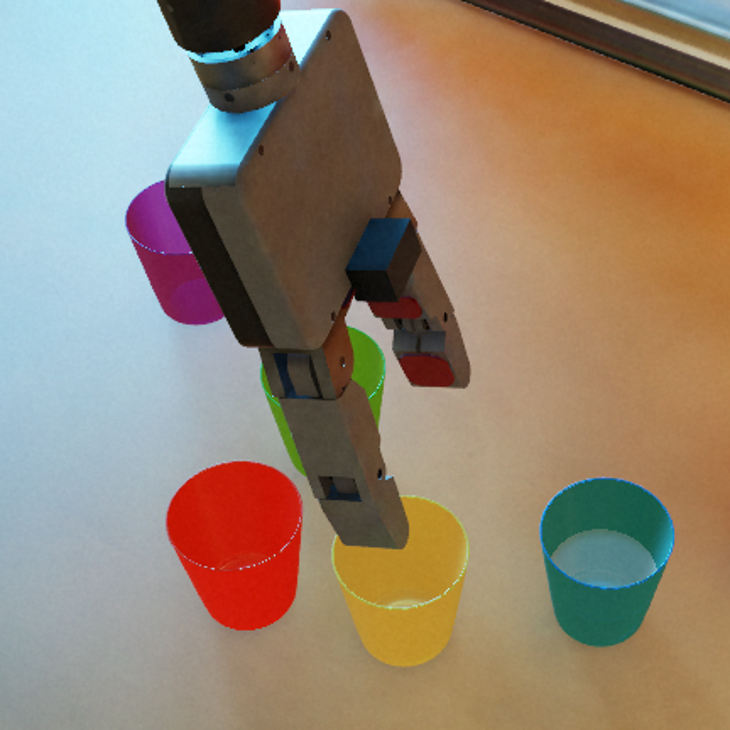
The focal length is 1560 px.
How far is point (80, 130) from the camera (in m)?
1.233
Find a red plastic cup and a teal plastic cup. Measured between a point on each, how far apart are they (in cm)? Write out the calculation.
Red plastic cup: at (207, 516), depth ≈ 93.6 cm
Teal plastic cup: at (597, 541), depth ≈ 94.6 cm
Offset across the image ≈ 23.5 cm
Depth offset = 94.6 - 93.6 = 1.0 cm
Straight-line distance = √(offset across the image² + depth offset²) = √(23.5² + 1.0²) = 23.5 cm
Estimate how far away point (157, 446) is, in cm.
103.1
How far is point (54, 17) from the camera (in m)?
1.327
